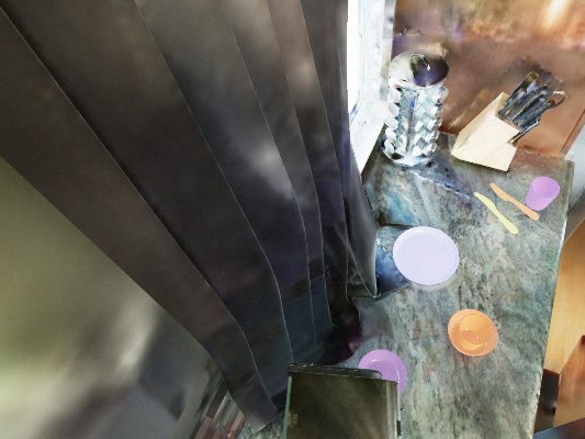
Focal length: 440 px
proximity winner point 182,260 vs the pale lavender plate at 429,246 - point 182,260
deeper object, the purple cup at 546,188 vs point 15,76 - the purple cup at 546,188
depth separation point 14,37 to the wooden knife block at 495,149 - 1099 millimetres
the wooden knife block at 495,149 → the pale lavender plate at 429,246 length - 372 millimetres
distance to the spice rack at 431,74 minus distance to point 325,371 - 393 millimetres
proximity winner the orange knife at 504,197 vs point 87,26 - point 87,26
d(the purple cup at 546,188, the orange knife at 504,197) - 116 millimetres
